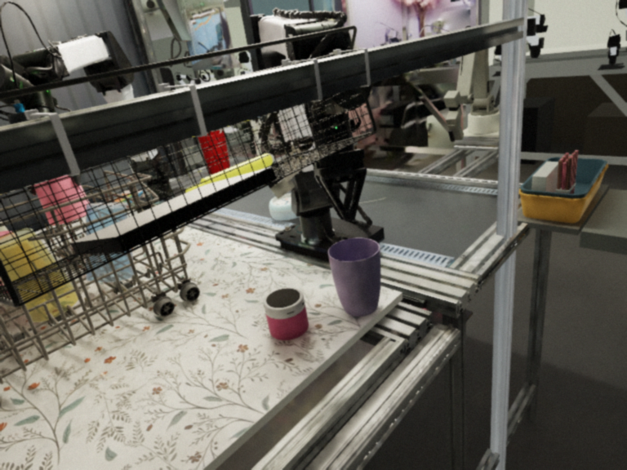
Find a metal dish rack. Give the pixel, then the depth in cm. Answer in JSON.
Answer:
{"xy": [165, 307], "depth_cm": 74.7}

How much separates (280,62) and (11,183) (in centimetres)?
67.9

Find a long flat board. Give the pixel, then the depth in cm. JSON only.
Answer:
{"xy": [168, 219], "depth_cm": 30.7}

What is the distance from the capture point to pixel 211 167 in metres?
1.580

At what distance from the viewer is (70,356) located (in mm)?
693

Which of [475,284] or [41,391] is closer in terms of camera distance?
[41,391]

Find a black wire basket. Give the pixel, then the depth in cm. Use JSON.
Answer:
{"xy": [71, 163], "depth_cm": 24.2}

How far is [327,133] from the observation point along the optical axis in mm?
621

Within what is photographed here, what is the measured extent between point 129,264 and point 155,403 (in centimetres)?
30.1

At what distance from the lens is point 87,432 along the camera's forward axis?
21.26 inches

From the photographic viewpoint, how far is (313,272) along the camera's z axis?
82.1cm

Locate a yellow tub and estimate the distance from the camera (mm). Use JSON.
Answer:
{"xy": [562, 207], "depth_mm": 839}

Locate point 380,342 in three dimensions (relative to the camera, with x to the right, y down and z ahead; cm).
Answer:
(10.0, 15.9, 64.9)

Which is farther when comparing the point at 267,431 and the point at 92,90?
the point at 92,90

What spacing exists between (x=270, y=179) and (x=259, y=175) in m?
0.012

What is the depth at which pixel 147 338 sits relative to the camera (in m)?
0.707

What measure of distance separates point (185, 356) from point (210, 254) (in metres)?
0.350

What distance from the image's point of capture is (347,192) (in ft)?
2.258

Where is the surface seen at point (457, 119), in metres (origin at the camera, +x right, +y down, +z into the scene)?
(0.393, -0.315, 1.192)

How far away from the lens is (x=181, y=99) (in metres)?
0.284

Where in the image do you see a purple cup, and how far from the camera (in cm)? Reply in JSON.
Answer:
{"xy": [363, 285], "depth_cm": 63.6}
